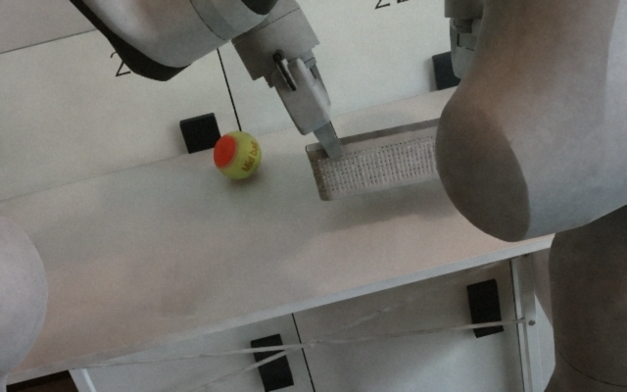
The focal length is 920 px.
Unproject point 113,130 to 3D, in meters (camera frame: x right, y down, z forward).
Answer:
(-0.290, -0.094, 1.328)

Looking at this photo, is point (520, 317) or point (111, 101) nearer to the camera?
point (111, 101)

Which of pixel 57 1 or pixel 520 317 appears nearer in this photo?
pixel 57 1

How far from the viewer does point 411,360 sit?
165.0 cm

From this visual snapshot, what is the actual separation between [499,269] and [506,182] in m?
1.089

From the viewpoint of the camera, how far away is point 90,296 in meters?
1.111

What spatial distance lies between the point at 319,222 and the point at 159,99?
13.12 inches

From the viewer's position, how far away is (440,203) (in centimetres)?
112.4

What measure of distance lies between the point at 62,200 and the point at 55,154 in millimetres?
71

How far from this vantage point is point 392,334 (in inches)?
61.18

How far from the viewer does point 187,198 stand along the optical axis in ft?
4.109

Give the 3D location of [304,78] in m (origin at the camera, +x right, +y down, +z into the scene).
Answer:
(-0.010, -0.122, 0.959)

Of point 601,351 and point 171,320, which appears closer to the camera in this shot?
point 601,351

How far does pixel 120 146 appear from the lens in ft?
4.407

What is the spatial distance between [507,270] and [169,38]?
849 millimetres

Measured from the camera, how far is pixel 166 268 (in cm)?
112.8

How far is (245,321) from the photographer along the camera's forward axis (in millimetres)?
1029

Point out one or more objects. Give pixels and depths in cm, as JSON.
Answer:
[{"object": "tennis ball", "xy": [235, 149], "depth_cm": 122.4}]
